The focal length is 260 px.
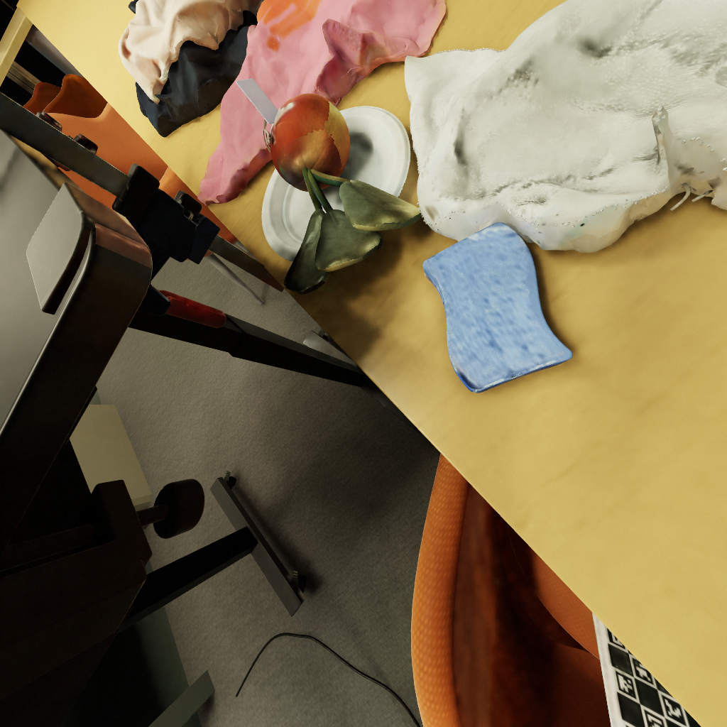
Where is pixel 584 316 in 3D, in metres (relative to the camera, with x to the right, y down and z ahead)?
(0.146, -0.031, 0.170)

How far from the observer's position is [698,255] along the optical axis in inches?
6.02

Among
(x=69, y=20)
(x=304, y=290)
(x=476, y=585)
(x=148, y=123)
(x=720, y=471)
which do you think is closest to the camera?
(x=720, y=471)

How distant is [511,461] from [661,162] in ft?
0.587

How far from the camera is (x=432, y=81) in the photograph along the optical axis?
234 millimetres

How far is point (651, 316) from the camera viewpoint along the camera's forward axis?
0.157 metres

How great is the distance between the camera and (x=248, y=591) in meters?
1.073

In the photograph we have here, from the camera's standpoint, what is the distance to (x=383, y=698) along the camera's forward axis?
81.6 cm

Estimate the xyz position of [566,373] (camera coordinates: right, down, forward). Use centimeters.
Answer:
(13.3, 0.7, 16.8)

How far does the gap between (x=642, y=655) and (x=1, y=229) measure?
0.393 metres

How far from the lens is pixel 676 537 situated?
13.7 centimetres

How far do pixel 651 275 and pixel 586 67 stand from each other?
0.124m

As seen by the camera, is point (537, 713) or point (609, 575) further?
point (537, 713)

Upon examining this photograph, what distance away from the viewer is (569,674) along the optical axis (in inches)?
13.99

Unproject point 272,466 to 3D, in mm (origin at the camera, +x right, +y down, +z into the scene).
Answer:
(-401, 455, 1136)

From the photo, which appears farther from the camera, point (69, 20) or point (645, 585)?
point (69, 20)

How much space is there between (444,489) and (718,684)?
0.558ft

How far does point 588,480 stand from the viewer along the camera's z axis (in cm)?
15.5

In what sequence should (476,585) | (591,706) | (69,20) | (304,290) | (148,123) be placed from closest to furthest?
1. (304,290)
2. (476,585)
3. (591,706)
4. (148,123)
5. (69,20)

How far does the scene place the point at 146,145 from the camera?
0.958 meters

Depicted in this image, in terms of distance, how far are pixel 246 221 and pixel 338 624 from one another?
1.253 metres

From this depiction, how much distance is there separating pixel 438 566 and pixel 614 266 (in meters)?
0.272

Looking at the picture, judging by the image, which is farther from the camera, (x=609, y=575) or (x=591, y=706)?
(x=591, y=706)
